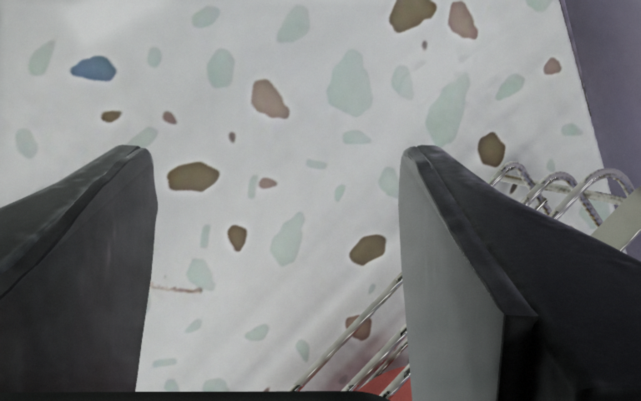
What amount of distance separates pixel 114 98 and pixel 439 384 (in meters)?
0.211

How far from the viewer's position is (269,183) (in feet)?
1.031

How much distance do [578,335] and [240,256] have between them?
10.35 inches

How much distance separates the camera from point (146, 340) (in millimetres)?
313

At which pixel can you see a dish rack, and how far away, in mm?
(624,217), 257 mm

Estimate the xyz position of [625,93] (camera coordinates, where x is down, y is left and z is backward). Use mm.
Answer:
(-57, -162, -405)

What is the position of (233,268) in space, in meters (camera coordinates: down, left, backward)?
(0.029, 0.037, -0.320)

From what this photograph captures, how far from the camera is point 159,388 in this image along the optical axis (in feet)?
1.059

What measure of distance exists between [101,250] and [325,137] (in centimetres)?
22.4

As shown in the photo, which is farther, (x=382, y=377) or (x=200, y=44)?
(x=382, y=377)

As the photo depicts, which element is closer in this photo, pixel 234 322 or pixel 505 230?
pixel 505 230

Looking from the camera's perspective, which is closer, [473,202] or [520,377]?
[520,377]

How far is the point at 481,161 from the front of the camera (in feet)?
1.178

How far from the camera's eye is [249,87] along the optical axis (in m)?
0.297

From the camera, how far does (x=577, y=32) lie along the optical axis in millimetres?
411

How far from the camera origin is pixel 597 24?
1.293ft

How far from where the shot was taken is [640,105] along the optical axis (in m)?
0.400
